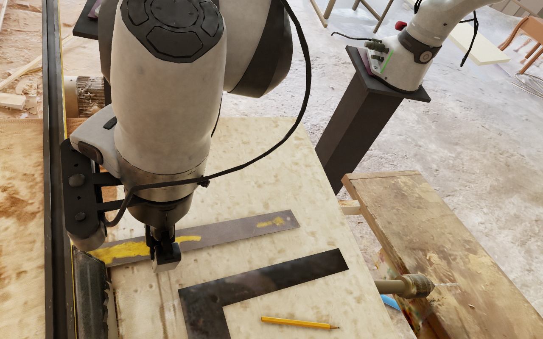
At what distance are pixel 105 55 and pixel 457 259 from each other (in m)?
0.838

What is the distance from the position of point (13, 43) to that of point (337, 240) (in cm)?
197.3

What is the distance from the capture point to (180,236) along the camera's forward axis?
0.519m

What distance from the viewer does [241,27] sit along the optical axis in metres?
0.323

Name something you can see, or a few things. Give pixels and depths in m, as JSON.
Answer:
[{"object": "circular saw blade", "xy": [112, 326], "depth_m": 0.406}, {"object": "yellow pencil", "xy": [320, 326], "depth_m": 0.497}]

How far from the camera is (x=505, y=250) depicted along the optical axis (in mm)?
1759

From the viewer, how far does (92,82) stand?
138.1 cm

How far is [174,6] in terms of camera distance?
0.240 metres

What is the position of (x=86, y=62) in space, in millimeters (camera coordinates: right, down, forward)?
(-959, -555, 1819)

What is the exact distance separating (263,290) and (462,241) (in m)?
0.603

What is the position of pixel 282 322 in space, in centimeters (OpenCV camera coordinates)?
(1.6, 21.1, 48.5)

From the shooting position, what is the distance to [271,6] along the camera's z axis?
0.337 meters

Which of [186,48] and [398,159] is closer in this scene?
[186,48]

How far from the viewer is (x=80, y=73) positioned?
5.745 feet

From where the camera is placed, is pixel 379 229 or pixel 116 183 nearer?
pixel 116 183

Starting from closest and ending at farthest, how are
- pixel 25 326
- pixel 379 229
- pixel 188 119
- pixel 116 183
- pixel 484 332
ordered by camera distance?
pixel 188 119 → pixel 116 183 → pixel 25 326 → pixel 484 332 → pixel 379 229

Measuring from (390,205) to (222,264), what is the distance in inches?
21.69

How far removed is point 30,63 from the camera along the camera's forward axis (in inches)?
65.45
